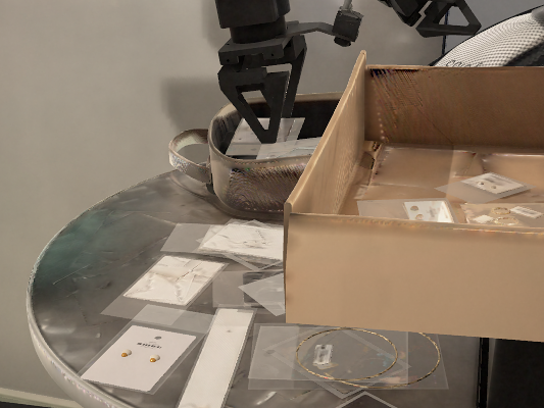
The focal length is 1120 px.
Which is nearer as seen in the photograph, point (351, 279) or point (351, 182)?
point (351, 279)

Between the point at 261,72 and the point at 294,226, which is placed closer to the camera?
the point at 294,226

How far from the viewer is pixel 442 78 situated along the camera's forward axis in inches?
35.30

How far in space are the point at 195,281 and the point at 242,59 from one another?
0.879 feet

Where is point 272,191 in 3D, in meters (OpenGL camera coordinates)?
(0.000, 0.012, -1.059)

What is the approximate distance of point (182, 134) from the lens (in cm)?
120.6

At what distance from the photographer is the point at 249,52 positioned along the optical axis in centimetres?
108.2

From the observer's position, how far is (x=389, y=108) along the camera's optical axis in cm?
91.7

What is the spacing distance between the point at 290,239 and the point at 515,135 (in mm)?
340

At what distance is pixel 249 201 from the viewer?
3.511ft

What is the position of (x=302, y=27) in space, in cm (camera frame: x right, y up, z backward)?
(3.1, 17.6, -111.4)

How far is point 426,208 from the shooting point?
792mm

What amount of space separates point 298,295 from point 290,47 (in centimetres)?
51.6

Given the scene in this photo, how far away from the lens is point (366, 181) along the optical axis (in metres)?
0.849

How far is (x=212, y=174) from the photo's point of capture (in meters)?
1.111

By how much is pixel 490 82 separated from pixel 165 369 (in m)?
0.341

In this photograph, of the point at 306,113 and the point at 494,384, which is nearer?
the point at 494,384
